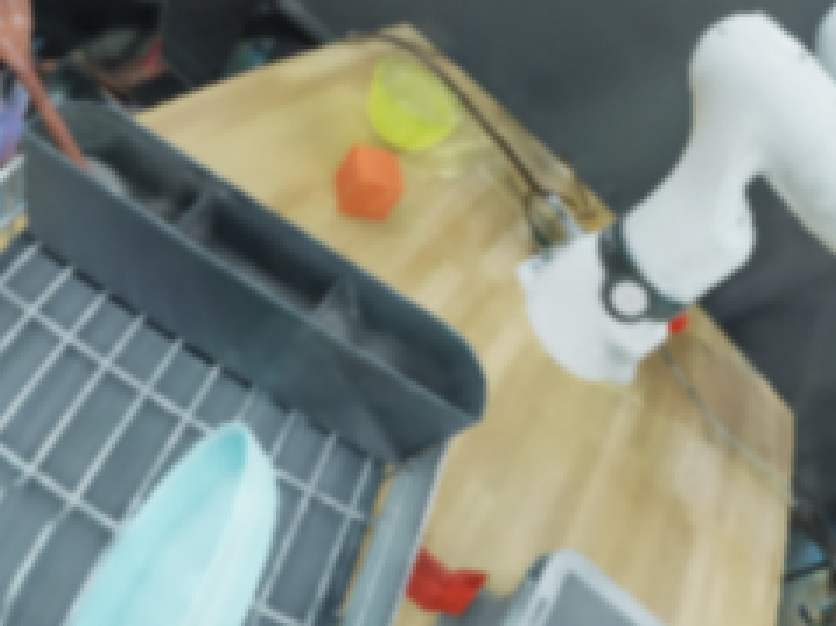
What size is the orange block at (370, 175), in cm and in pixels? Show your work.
Physical span ≈ 6.6 cm
Opposite edges: (360, 216), (377, 151)
Apparent span = √((377 - 360)² + (216 - 151)²) = 67 px
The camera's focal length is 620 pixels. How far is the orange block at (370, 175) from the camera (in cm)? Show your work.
Depth = focal length × physical span / apparent span = 620 × 6.6 / 67 = 61.1 cm
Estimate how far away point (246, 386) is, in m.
0.399
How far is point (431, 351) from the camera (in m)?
0.382
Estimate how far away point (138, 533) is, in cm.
30.0
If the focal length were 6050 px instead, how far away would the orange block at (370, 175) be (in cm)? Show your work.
Depth = focal length × physical span / apparent span = 6050 × 6.6 / 67 = 596.0 cm
